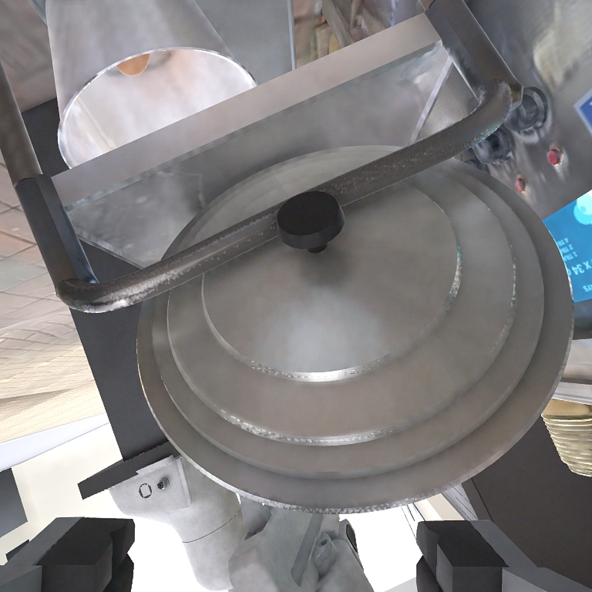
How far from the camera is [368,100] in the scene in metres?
0.307

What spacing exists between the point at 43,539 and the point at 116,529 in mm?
12

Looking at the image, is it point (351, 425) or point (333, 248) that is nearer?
point (351, 425)

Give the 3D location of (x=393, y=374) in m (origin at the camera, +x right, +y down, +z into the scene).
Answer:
(0.047, 0.037, 0.184)

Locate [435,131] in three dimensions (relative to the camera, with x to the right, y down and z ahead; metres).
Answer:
(0.201, -0.238, 0.555)

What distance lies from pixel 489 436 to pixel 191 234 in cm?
23.2

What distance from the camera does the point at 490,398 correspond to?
175 mm

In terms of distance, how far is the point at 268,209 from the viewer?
0.229 metres

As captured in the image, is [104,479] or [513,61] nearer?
[513,61]

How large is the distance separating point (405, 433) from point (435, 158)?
0.517ft

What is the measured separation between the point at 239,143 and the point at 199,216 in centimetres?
6.6

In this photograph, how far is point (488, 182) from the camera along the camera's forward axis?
25.6cm

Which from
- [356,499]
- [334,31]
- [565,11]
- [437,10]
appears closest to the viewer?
[356,499]

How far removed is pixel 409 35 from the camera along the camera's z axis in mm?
270

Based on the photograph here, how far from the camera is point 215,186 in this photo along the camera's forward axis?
1.083 feet

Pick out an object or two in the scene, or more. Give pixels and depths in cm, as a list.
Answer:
- metal cart (114, 295): 22.3 cm

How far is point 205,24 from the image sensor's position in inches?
17.29

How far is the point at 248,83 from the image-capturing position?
0.483 meters
